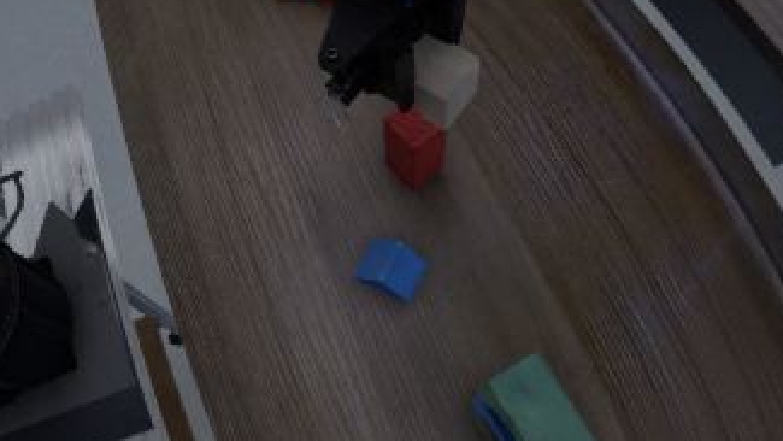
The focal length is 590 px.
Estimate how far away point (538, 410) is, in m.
0.251
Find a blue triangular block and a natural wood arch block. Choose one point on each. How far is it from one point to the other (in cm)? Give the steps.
Blue triangular block: at (386, 271), depth ≈ 35.7 cm
Natural wood arch block: at (456, 66), depth ≈ 25.9 cm
Offset in the image plane ≈ 10.2 cm
Depth offset = 35.7 - 25.9 = 9.8 cm
Total distance = √(offset in the image plane² + depth offset²) = √(10.2² + 9.8²) = 14.1 cm
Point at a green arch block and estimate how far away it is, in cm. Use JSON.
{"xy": [511, 396], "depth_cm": 25.4}
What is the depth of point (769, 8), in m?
0.272
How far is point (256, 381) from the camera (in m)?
0.358
